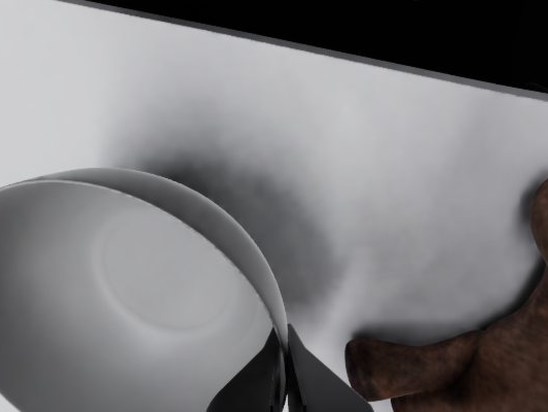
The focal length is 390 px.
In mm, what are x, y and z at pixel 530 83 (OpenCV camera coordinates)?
(514, -245, 784)

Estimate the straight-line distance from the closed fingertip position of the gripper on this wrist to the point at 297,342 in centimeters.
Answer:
2.5

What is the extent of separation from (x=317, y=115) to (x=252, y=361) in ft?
0.406

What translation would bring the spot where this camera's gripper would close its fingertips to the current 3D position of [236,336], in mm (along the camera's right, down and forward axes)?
(-27, 15, 45)

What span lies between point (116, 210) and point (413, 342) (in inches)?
7.84

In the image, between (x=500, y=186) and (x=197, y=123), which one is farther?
(x=197, y=123)

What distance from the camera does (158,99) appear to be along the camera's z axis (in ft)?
0.741

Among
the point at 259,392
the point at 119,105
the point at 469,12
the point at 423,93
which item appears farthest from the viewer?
the point at 469,12

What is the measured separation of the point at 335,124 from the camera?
20.4cm

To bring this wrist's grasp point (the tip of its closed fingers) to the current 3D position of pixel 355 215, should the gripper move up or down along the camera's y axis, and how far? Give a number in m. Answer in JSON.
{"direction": "up", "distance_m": 0.059}

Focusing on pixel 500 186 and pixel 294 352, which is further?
pixel 500 186

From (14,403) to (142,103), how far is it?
0.596 feet

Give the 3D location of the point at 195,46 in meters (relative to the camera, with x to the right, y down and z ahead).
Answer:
(-0.041, -0.084, 0.207)

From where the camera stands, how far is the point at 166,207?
0.146 meters

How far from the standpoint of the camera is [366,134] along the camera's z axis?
0.202 meters

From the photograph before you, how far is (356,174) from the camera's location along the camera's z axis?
0.697 feet

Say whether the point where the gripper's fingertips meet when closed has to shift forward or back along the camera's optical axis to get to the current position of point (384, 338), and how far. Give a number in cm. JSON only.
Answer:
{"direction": "forward", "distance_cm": 5.8}

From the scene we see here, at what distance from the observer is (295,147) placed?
21.5cm

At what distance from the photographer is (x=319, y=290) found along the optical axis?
25.1 cm

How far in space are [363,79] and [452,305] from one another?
14.0 centimetres

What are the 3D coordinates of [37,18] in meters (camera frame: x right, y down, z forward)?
(-0.137, -0.108, 0.225)

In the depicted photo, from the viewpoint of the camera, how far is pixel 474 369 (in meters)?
0.199

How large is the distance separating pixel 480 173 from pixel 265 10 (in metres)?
0.820

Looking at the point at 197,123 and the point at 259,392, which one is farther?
the point at 197,123

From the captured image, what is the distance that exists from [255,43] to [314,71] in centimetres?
3.3

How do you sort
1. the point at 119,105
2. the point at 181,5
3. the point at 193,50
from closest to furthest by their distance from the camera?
the point at 193,50 < the point at 119,105 < the point at 181,5

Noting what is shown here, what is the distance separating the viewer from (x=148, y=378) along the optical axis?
25.2cm
